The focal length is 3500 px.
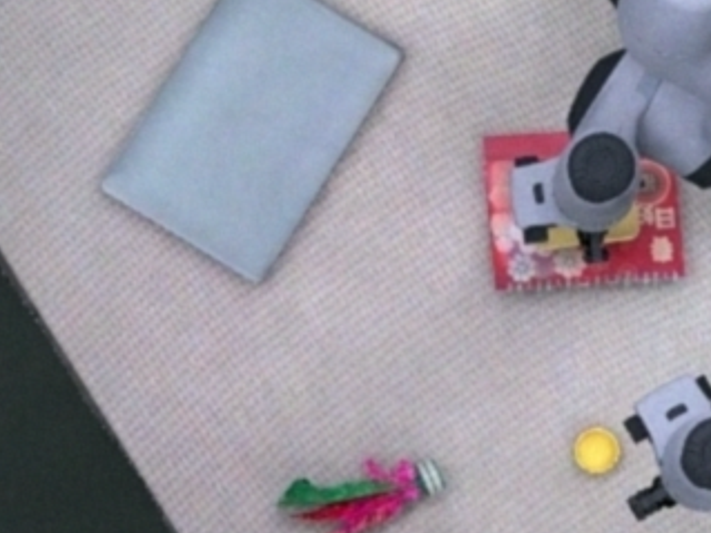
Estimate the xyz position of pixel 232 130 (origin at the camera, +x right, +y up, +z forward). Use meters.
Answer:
(-0.135, 0.150, 3.868)

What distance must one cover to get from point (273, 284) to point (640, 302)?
40.6cm

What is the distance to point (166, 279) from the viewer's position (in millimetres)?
3866

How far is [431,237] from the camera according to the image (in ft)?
12.69

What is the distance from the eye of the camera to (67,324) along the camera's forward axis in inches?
152.03

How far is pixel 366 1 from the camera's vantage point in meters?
3.90

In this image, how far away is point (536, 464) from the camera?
3.84m

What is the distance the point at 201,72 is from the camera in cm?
387.6

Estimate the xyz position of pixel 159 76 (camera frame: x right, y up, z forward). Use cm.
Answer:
(-21.7, 21.0, 389.2)

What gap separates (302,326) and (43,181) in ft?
1.08

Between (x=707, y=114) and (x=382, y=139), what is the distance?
1.752 ft

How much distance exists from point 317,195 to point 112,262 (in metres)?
0.24

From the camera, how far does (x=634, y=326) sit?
385.2 cm

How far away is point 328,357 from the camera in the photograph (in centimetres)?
385.3
